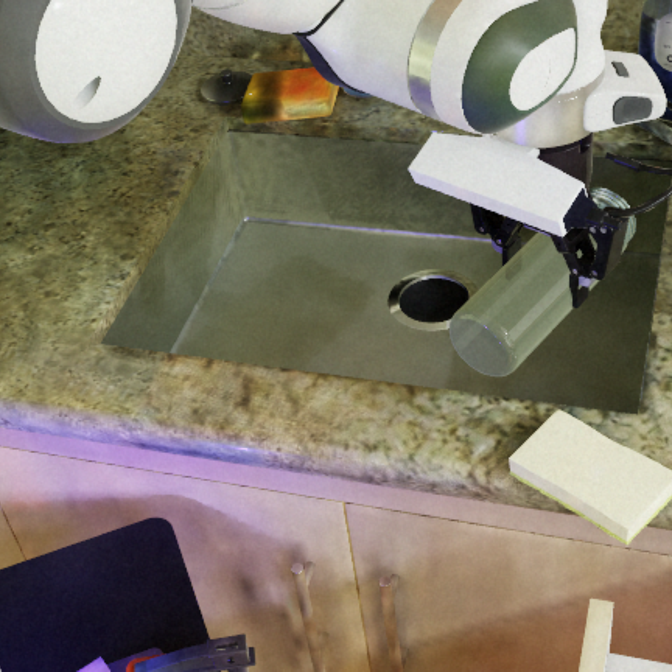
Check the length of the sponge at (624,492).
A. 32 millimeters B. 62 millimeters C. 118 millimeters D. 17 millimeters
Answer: C
